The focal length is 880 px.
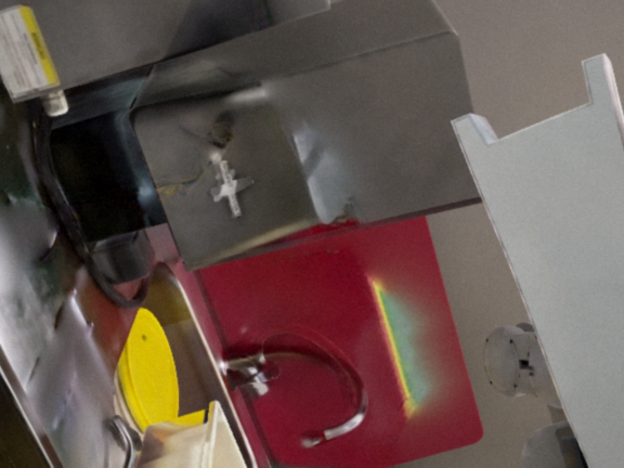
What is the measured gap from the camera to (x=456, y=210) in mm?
1507

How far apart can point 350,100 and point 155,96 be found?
0.205 metres

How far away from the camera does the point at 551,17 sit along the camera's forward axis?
136.4cm

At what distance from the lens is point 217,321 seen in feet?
4.966

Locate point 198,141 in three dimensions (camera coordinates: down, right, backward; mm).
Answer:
(-96, -118, -910)

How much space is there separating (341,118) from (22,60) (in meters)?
0.317

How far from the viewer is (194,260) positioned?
0.964m

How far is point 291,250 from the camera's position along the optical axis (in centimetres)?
147.0

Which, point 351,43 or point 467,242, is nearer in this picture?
point 351,43

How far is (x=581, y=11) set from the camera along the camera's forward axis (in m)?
1.359

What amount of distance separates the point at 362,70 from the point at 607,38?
65.5cm

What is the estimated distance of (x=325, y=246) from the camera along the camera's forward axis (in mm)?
1471

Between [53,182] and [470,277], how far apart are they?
2.720 feet

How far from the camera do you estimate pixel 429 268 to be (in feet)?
4.928

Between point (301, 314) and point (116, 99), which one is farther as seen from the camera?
point (301, 314)

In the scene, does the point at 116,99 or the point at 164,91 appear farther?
the point at 116,99

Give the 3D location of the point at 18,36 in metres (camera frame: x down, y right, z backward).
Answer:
(-0.181, -0.268, -0.796)

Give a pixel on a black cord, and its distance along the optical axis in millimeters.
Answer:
(82, 252), 1018 millimeters
